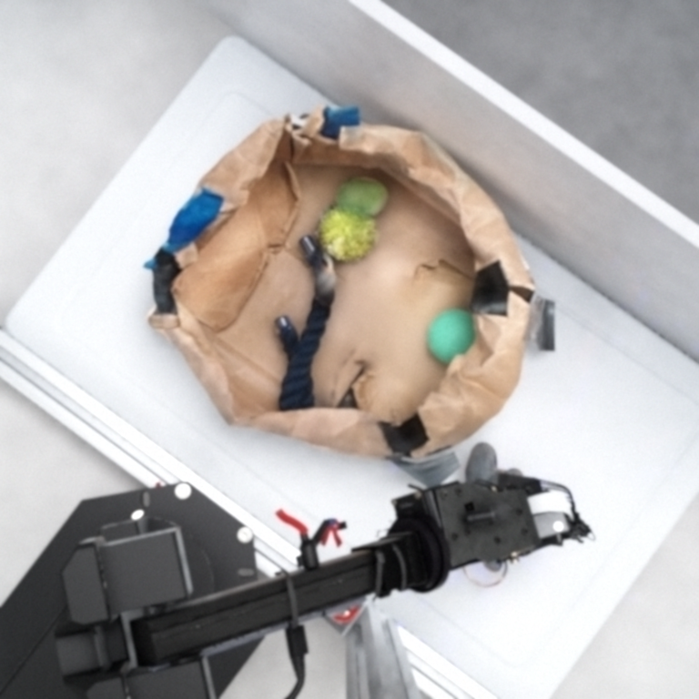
farthest of the green plush toy located at (342, 230) and the spot at (457, 59) - the green plush toy located at (342, 230)
the spot at (255, 333) depth value - 106.4 centimeters
the dark blue rope toy located at (298, 389) camera depth - 104.4 centimeters
